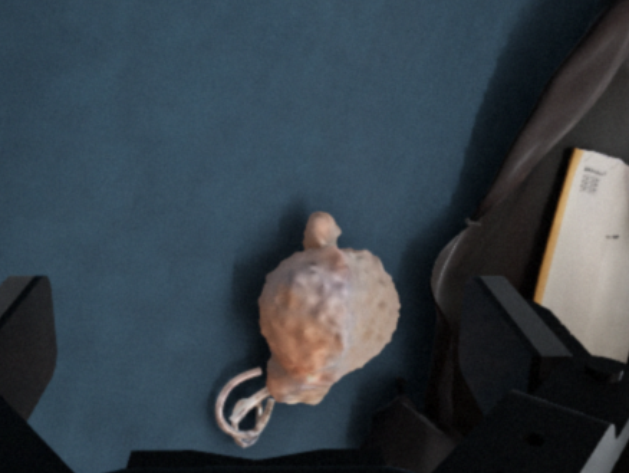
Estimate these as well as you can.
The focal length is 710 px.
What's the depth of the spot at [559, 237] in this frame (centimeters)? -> about 44.4 centimeters
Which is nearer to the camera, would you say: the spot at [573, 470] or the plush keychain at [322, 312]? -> the spot at [573, 470]
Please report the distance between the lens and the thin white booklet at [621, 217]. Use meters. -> about 0.505 meters
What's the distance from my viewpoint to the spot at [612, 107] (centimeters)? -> about 45.9 centimeters
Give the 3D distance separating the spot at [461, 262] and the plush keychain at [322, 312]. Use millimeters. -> about 148 millimeters
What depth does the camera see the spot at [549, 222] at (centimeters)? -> about 44.8 centimeters
